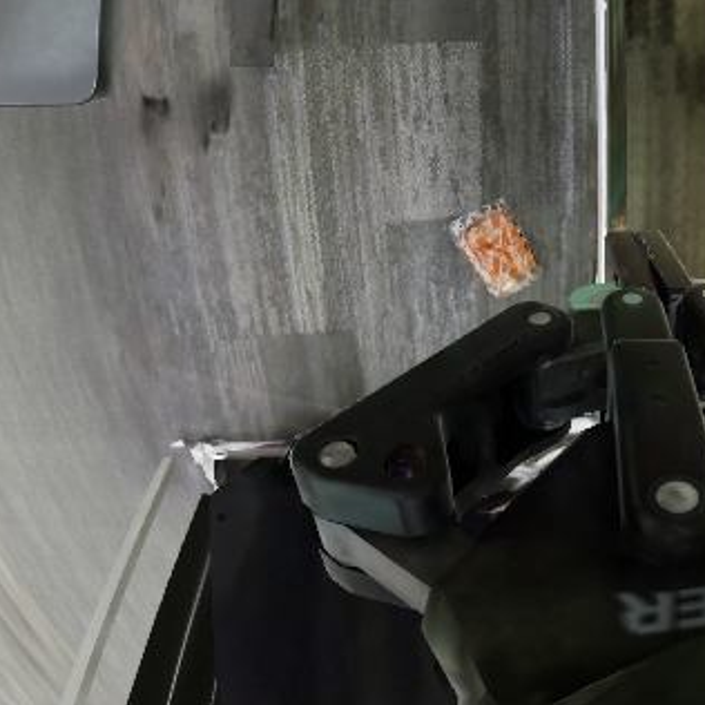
The Euclidean distance from the orange packet seen at (489, 230) to the surface at (378, 143) measures two hundred forty-two millimetres.
The camera is separated from the surface at (308, 380) by one thousand two hundred seven millimetres.
Along the camera's viewing axis, the orange packet seen at (489, 230) is one thousand twenty-nine millimetres out.
